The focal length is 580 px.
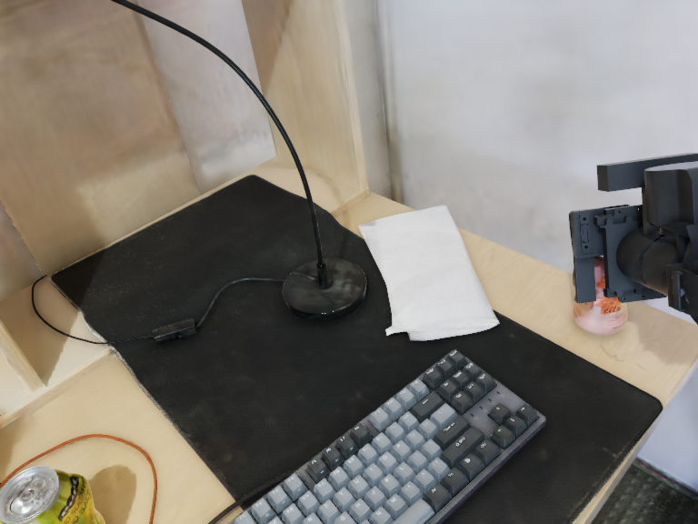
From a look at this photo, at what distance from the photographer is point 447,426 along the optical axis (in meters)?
0.615

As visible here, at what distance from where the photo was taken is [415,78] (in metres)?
1.308

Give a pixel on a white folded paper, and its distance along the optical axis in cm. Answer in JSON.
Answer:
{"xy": [430, 246], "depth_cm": 90.1}

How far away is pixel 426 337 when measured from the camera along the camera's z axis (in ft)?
2.444

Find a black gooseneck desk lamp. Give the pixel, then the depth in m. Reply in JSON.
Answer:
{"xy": [319, 290], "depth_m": 0.829}

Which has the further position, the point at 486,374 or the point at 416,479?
the point at 486,374

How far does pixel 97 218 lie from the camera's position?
38.37 inches

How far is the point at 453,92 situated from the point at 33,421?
0.986 m

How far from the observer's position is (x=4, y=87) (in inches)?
31.91

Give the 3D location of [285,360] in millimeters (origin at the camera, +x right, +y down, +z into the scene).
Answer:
(-82, 128, 758)

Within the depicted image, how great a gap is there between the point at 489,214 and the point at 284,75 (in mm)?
586

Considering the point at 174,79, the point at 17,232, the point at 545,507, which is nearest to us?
the point at 545,507

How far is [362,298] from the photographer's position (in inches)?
32.37

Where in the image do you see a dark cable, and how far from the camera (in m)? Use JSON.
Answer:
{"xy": [270, 482], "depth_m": 0.614}

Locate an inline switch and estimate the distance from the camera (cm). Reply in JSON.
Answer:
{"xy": [161, 337], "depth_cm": 79.2}

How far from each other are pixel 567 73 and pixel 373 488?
32.44 inches

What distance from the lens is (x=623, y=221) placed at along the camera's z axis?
0.599m

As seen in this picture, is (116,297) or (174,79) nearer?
(116,297)

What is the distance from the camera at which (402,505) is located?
1.815 ft

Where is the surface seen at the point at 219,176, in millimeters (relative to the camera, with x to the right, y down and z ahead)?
(-257, -170, 1159)

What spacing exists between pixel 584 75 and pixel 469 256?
1.377 feet
